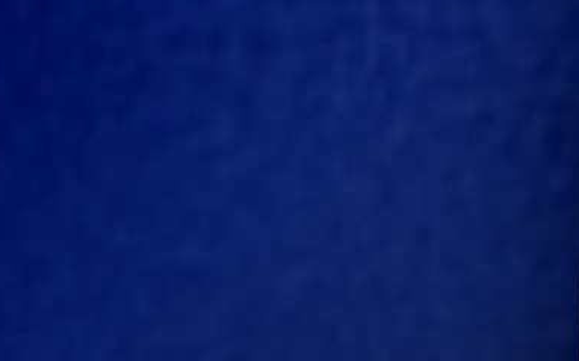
### Could you estimate how far the point at column 416, row 302 is from the camera?
Around 2.6 m.

### Could you estimate how far the point at column 203, row 271 is from the camera?
Around 2.6 m.

### Could you estimate how far the point at column 357, row 240 is from the camera?
Around 2.6 m.

### Could you estimate how far the point at column 62, row 30 is from the camera?
Around 2.5 m.

### Could you estimate how far the point at column 352, row 293 is from the camera?
Around 2.6 m.

### Could you estimate how far the point at column 0, row 360 is from the camera?
Around 2.6 m.

### How far does the point at column 460, row 212 lie from the point of view of this shot?
Around 2.6 m.

